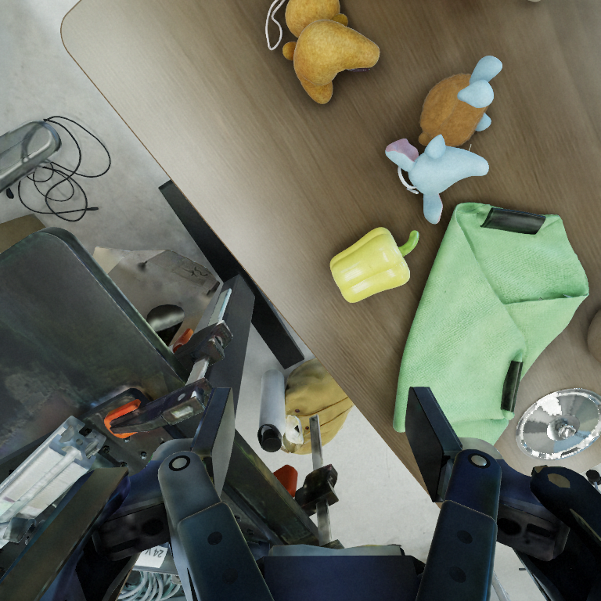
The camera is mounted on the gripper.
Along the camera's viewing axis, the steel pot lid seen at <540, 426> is 41.3 cm out.
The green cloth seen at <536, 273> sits 33.9 cm from the camera.
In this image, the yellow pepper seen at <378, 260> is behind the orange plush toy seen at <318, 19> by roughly 5.0 cm.
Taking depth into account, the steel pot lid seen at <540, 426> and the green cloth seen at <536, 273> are 18.0 cm apart.
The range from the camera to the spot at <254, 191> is 30.7 cm.
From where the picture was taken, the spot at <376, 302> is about 35.1 cm away.
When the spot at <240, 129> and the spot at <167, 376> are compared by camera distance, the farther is the spot at <167, 376>.
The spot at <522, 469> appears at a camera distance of 44.3 cm.
